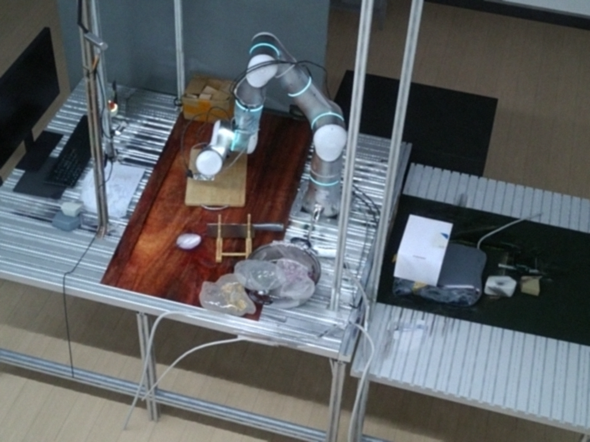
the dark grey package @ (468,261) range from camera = 366 cm
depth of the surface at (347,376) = 411 cm
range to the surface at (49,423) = 387 cm
